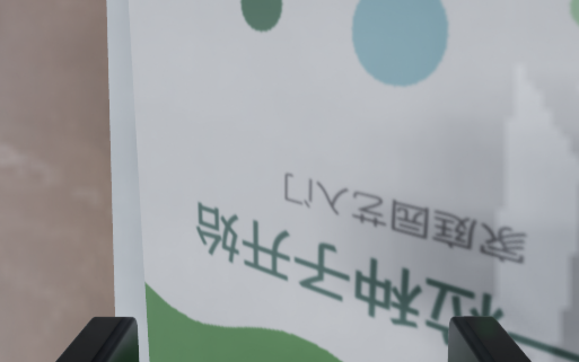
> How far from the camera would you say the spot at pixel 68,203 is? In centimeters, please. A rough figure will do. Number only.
32
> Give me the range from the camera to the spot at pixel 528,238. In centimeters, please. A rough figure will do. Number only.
12
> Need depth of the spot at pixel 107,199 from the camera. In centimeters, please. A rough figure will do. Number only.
30
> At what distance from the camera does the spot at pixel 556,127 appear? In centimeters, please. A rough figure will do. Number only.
11
